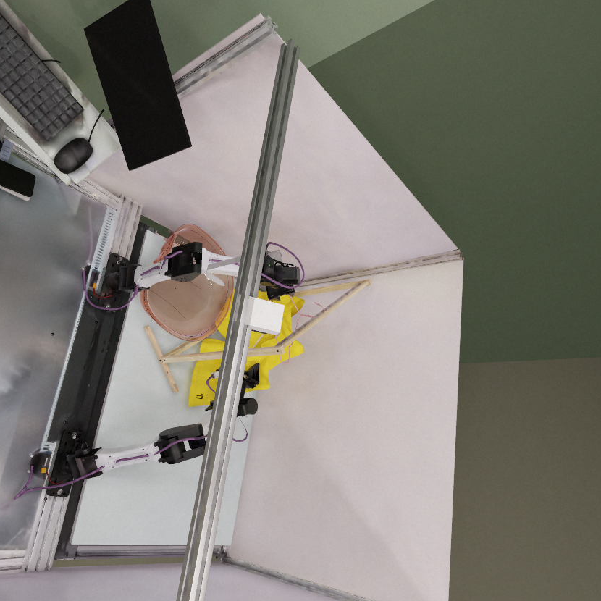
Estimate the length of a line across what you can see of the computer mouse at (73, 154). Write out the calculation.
Physical span ≈ 10.4 cm
Edge pixels: (58, 170), (87, 141)
Apparent span = √((87 − 58)² + (170 − 141)²) = 41 px
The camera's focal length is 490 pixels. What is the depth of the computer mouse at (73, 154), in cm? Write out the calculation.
Depth = focal length × physical span / apparent span = 490 × 10.4 / 41 = 124.3 cm
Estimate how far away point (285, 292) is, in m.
1.69
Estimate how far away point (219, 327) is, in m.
1.99
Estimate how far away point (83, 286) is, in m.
1.64
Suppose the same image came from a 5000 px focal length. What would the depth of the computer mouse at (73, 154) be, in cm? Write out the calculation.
Depth = focal length × physical span / apparent span = 5000 × 10.4 / 41 = 1268.3 cm
